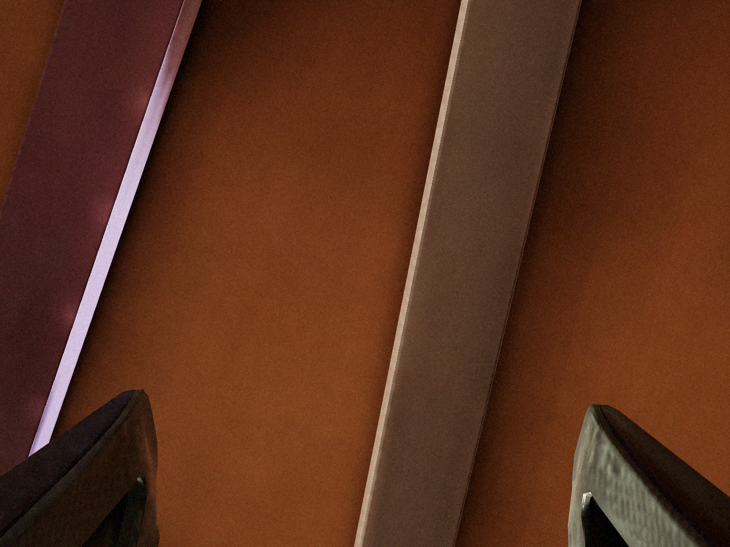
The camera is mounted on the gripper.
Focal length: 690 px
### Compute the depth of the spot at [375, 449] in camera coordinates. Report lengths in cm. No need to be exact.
18

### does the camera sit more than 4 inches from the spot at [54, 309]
Yes

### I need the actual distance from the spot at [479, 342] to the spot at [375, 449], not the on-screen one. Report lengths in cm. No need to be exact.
4

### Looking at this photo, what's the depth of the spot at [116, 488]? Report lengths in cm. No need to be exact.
8

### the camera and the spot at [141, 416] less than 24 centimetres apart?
Yes

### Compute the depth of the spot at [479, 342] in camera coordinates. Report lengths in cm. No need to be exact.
17

